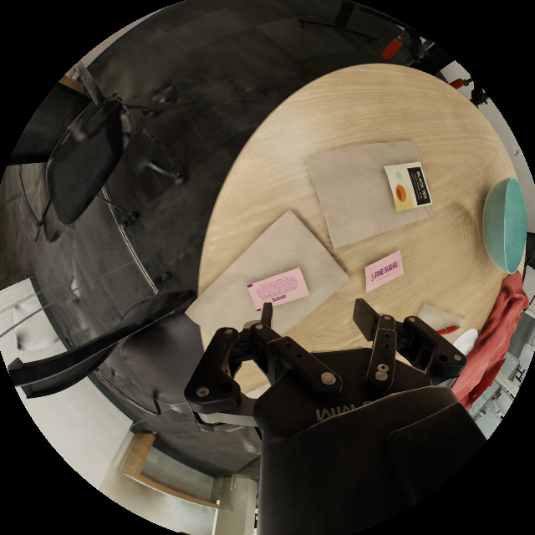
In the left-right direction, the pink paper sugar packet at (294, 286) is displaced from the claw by 13mm left.
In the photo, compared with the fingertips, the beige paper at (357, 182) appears higher.
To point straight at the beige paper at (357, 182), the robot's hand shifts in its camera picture up.
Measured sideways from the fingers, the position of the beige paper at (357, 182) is 57mm right.
